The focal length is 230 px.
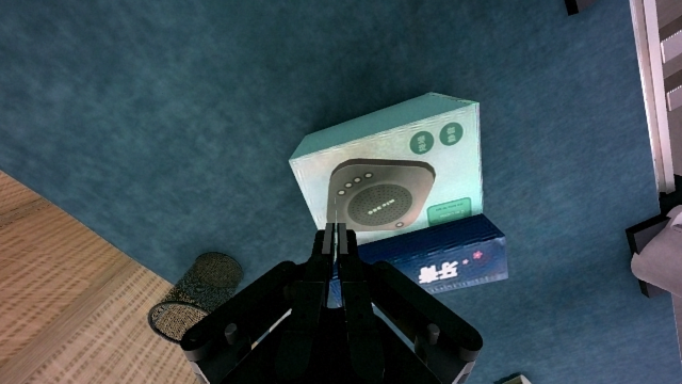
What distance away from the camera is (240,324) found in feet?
0.343

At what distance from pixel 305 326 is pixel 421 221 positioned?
16.3 cm

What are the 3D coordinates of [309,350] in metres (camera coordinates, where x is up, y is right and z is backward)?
(-0.057, -0.011, -0.083)

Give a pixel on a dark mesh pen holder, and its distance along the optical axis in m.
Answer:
(234, 269), 0.369 m

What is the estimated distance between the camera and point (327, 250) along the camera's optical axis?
144 millimetres

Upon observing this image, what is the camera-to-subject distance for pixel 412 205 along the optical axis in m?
0.216

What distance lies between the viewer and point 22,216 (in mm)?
859

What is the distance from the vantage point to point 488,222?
206 millimetres

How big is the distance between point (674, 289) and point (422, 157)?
46.8 cm

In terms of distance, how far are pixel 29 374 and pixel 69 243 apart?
0.441m

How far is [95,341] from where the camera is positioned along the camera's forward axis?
25.40 inches

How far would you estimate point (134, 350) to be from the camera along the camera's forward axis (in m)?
0.724

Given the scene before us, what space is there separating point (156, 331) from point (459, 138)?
1.425ft

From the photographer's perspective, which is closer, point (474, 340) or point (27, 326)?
point (474, 340)

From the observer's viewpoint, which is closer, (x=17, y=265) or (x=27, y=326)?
(x=27, y=326)

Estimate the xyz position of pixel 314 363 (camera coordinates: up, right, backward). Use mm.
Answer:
(-64, -10, -86)

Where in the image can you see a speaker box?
[425, 160]

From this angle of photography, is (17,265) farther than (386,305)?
Yes

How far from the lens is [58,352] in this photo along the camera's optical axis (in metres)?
0.575
